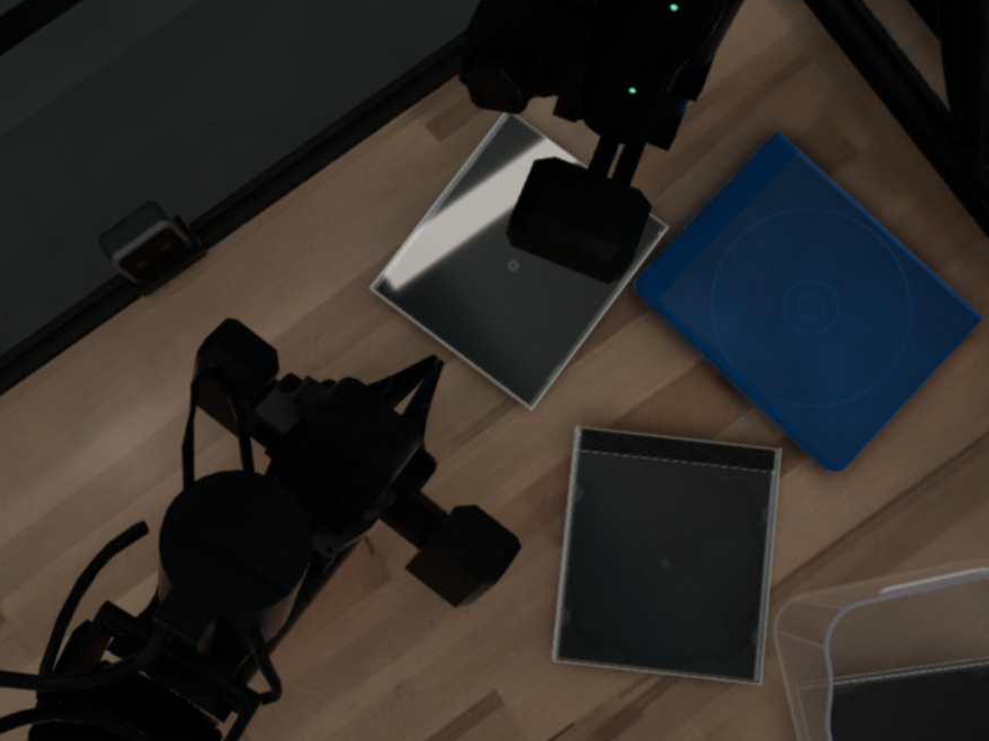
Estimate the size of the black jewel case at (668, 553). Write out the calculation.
Actual size ~ 14.1 cm
Edge pixels: (656, 672), (680, 437)
Size in pixels = sqrt((680 - 656)**2 + (672 - 437)**2) = 236 px
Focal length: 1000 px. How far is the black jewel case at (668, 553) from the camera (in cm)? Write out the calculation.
Distance from the camera = focal length * actual size / size in pixels = 1000 * 14.1 / 236 = 59.7 cm
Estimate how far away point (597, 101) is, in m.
0.479
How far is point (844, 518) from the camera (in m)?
0.617
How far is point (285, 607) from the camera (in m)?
0.387
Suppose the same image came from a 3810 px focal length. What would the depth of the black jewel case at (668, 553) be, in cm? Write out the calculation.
Distance from the camera = focal length * actual size / size in pixels = 3810 * 14.1 / 236 = 227.6 cm
